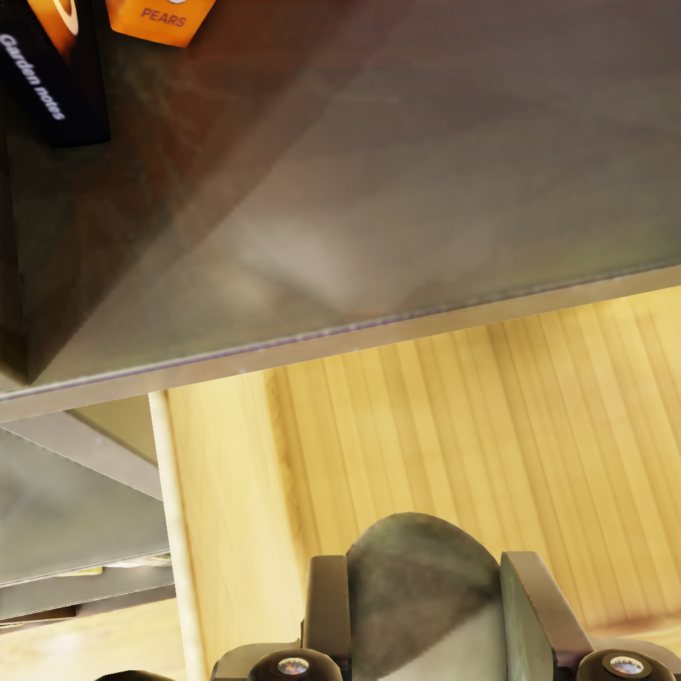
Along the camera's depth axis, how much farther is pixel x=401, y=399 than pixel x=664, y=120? Looks like 34.0 cm.
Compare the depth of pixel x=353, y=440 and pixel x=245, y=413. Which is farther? Pixel x=353, y=440, I'd say.
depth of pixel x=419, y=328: Its depth is about 15.7 cm.
